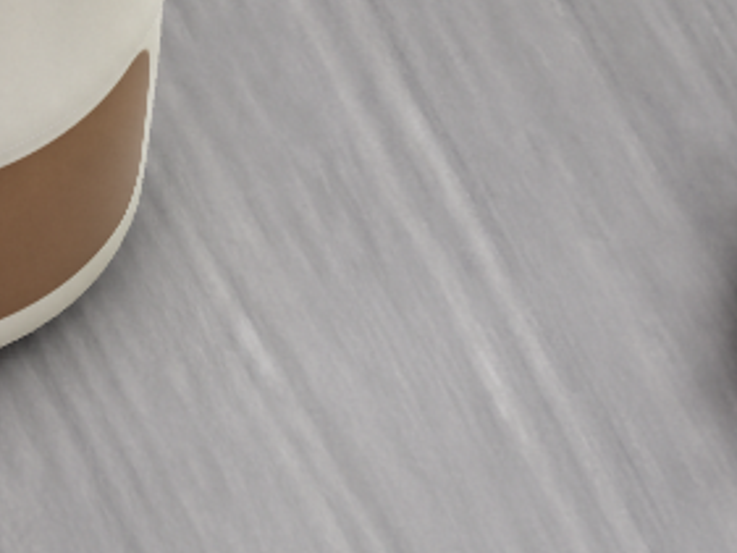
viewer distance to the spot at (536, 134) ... 68.6 cm.
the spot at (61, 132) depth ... 63.3 cm.
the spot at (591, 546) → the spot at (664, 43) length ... 7.7 cm.
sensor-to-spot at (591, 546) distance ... 64.9 cm.
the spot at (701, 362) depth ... 66.6 cm.
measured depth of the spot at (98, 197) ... 65.1 cm.
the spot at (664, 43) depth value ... 69.5 cm.
